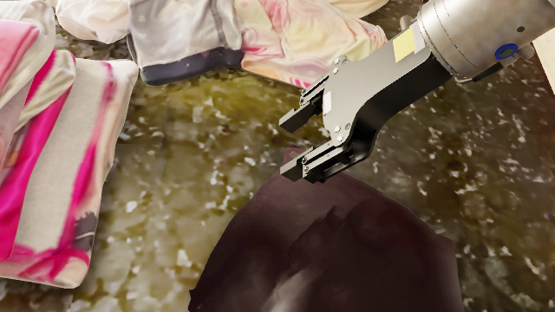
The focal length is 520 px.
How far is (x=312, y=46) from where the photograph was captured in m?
0.559

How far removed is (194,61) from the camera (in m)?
0.523

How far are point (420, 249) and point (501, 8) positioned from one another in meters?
0.196

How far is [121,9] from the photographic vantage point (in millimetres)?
526

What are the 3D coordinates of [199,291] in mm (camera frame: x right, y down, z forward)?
(-58, 100, 382)

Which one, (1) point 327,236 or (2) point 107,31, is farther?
(2) point 107,31

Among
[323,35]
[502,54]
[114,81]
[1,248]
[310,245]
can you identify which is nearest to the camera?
[502,54]

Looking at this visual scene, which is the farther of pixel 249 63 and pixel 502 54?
pixel 249 63

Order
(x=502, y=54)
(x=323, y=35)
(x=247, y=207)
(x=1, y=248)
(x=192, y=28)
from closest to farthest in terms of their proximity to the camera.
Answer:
(x=502, y=54) → (x=1, y=248) → (x=247, y=207) → (x=192, y=28) → (x=323, y=35)

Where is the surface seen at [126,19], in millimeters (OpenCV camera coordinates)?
(-155, -140, 530)

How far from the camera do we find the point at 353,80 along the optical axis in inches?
14.88

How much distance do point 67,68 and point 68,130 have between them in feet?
0.206

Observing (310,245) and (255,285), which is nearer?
(255,285)

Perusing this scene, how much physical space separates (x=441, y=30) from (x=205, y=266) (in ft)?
0.782

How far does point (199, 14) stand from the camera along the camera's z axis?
0.530 meters

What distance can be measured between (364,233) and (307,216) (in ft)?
0.157

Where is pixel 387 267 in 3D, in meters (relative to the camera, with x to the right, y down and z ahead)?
(0.084, 0.086, 0.399)

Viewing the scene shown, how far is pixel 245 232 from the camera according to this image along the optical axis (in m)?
0.406

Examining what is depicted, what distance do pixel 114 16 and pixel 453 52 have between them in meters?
0.352

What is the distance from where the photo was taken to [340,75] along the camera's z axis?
1.294ft

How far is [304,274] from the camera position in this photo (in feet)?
1.270

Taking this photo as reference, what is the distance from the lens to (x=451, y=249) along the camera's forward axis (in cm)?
42.9
